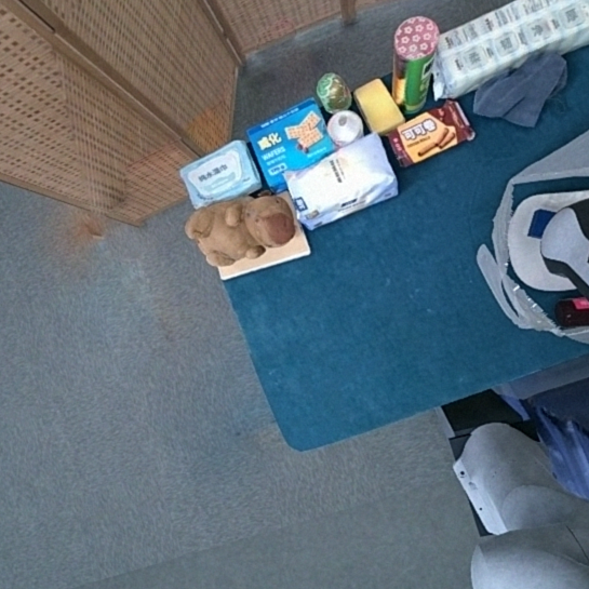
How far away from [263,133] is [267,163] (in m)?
0.069

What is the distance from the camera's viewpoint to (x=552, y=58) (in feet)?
2.390

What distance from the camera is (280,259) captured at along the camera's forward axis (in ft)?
2.862

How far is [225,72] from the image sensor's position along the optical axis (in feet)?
5.156

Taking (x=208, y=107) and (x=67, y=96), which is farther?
(x=208, y=107)

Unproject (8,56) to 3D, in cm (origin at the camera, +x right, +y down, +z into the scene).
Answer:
(-59.5, -49.6, 81.0)

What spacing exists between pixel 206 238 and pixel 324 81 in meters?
0.394

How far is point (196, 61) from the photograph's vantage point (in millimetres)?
1338

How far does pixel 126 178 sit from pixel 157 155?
169 mm

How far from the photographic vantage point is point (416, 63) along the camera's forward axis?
63.0 centimetres

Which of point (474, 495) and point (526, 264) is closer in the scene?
point (526, 264)

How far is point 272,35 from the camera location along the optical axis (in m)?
1.586

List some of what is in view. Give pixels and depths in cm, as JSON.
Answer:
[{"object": "grey-blue cloth", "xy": [496, 95], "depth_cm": 75.9}, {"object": "brown snack package", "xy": [417, 145], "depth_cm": 78.8}, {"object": "brown capybara plush", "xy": [251, 222], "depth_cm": 78.3}, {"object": "white cylinder", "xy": [348, 132], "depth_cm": 78.1}]

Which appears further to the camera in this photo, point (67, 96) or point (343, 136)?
point (67, 96)

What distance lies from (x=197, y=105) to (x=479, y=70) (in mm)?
999

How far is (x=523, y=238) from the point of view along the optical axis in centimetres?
72.8

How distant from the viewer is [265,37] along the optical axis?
158.8cm

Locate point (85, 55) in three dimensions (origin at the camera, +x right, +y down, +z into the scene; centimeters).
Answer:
(-46.8, -53.9, 86.8)
